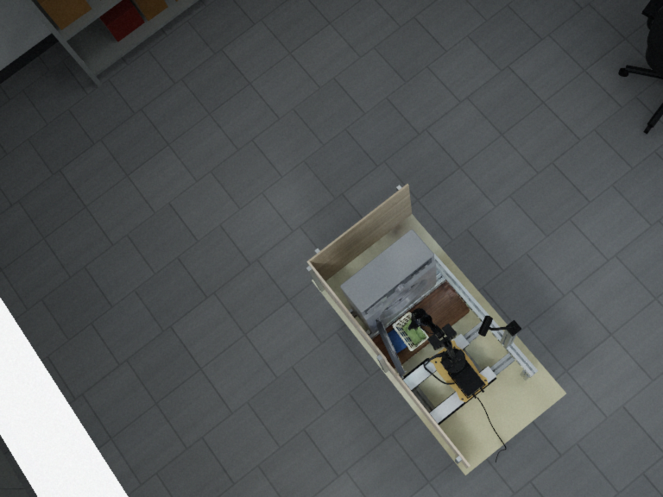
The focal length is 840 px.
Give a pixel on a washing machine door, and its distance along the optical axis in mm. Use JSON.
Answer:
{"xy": [394, 357], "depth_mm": 3325}

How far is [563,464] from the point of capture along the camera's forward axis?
4228 mm

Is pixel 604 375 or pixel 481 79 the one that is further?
pixel 481 79

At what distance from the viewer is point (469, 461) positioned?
3.606 metres

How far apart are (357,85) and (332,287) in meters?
1.559

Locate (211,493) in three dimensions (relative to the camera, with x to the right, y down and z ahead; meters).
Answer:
(-0.629, 1.292, 4.409)

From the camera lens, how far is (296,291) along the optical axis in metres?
4.650

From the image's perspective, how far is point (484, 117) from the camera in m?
4.786

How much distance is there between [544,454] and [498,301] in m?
0.818

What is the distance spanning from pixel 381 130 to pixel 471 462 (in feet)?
6.727

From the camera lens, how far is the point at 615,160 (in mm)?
4620

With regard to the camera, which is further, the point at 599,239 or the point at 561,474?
the point at 599,239

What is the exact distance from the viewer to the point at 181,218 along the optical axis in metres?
4.855

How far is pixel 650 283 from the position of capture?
4416 millimetres

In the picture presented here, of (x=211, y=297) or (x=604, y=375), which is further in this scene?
(x=211, y=297)

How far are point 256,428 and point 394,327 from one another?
1.250m

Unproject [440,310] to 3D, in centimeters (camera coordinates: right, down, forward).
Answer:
(47.8, 27.0, 366.9)

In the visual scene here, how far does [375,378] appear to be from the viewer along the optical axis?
175.75 inches
